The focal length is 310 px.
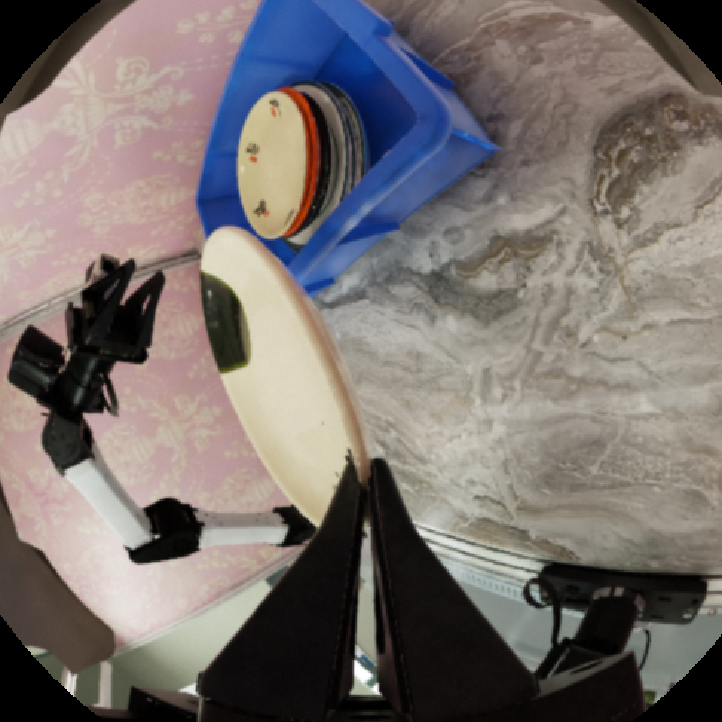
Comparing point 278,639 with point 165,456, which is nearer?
point 278,639

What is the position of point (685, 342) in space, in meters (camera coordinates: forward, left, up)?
(0.114, -0.199, 0.011)

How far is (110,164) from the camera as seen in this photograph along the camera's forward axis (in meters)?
0.323

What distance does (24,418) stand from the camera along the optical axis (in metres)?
0.483

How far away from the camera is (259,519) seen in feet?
1.725

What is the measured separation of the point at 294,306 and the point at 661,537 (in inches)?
13.00

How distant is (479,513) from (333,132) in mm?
426

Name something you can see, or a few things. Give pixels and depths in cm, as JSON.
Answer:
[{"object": "cream plate", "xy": [305, 367], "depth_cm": 11.8}]

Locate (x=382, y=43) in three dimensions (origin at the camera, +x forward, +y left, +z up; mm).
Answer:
(94, -9, 156)

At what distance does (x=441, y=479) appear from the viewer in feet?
1.135

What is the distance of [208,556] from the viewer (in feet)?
2.434

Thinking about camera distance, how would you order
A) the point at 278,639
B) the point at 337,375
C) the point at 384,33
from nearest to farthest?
the point at 278,639 < the point at 337,375 < the point at 384,33

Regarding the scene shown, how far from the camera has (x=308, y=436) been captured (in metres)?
0.144

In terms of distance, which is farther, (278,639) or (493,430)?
(493,430)

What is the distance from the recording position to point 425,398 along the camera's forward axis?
31.8 centimetres

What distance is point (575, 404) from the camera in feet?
0.629

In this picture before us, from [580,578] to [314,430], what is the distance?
1.058ft

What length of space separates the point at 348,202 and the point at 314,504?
0.547 feet
